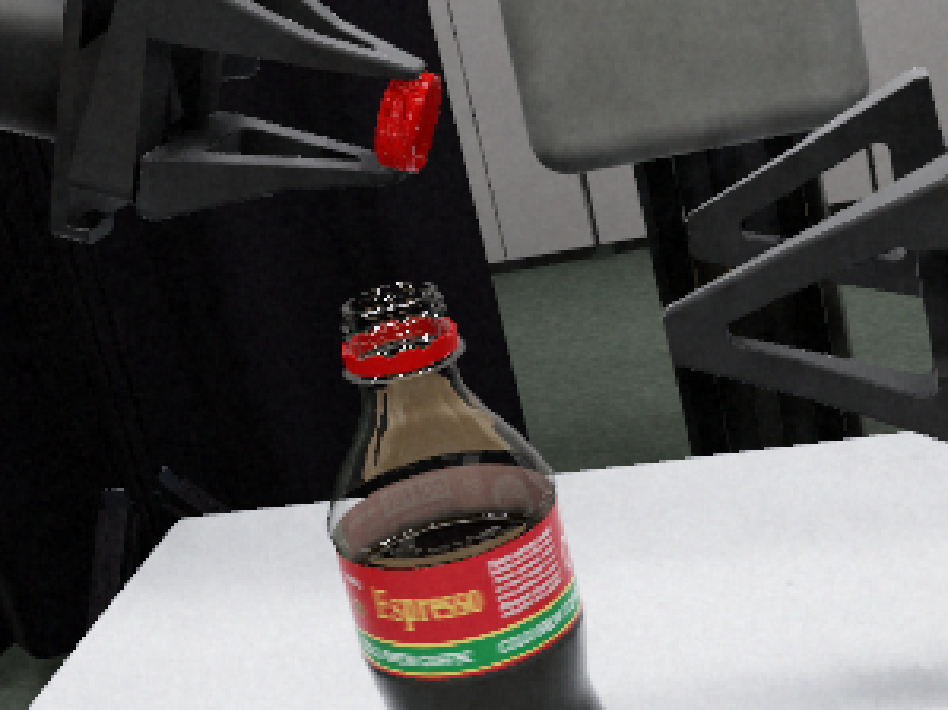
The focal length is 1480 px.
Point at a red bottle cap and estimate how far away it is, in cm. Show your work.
Location: (401, 106)
Opposite edges: (395, 167), (417, 79)
Apparent span = √((417 - 395)² + (167 - 79)²) = 91 px
Actual span ≈ 2.6 cm
Distance from the camera = focal length × actual span / apparent span = 1480 × 2.6 / 91 = 42.3 cm
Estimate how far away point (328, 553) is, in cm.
63.1
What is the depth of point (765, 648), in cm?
47.2
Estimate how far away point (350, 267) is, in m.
1.768
